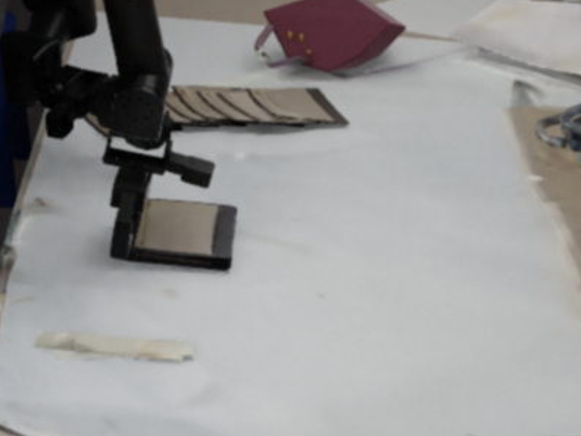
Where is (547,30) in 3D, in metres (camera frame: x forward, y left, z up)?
(3.550, -0.567, 0.413)

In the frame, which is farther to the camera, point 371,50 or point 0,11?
point 371,50

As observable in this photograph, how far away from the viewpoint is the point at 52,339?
234.1cm

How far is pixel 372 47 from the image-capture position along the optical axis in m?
3.444

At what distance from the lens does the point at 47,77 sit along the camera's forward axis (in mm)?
2877

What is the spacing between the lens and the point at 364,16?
3.446 meters

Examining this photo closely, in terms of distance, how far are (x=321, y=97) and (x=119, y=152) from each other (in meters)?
0.801

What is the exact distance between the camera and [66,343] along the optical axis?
233.0 centimetres

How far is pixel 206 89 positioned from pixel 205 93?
3.3cm

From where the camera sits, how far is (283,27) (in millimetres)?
3414

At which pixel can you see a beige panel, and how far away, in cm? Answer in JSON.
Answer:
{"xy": [174, 223], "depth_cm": 266.5}

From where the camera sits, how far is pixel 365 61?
3.486 meters

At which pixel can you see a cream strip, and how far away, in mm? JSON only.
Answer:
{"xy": [143, 348], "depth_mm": 2332}

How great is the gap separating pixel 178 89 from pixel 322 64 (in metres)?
0.339

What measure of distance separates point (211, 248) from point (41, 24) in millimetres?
672

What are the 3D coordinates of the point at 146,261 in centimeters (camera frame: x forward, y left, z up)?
(258.3, 23.1, -6.9)

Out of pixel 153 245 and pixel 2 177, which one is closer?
pixel 153 245

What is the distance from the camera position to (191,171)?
2.547 meters
